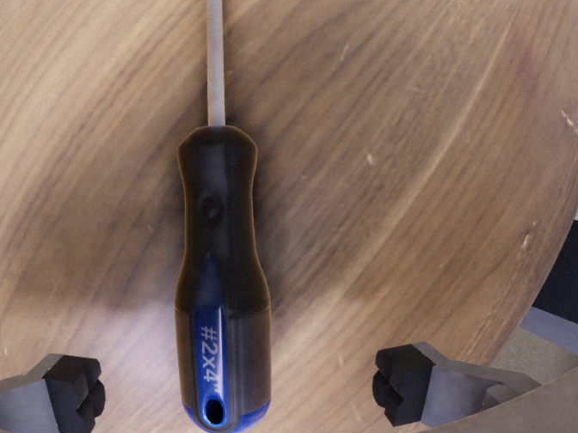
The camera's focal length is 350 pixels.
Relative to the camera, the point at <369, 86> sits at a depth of 5 in.
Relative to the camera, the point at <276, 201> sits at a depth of 5 in.
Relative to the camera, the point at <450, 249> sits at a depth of 6 in.
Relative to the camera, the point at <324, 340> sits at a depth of 6 in.
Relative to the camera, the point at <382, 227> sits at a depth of 6 in.
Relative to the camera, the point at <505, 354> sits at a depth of 48 in.
